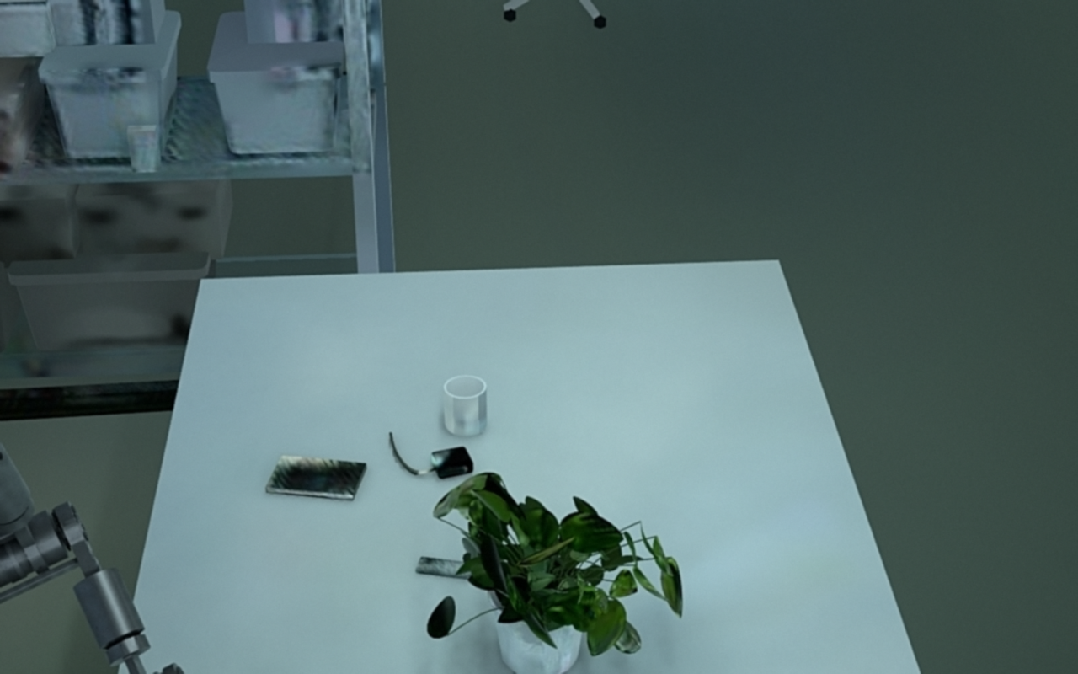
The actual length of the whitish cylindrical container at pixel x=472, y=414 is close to 0.4 ft.
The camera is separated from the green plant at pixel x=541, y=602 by 8.7 ft.
